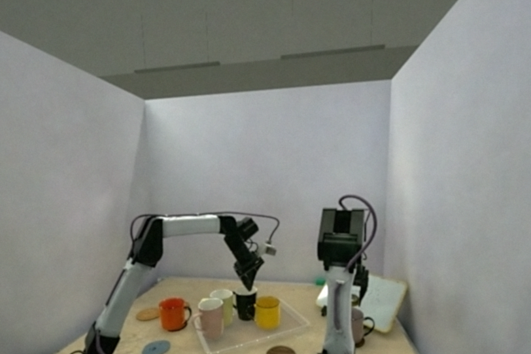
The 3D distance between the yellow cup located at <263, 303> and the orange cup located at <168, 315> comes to 347 millimetres.
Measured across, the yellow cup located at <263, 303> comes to 122 millimetres.
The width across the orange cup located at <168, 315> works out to 115 millimetres.
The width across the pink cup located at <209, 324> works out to 110 millimetres.
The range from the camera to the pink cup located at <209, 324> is 883 millimetres.
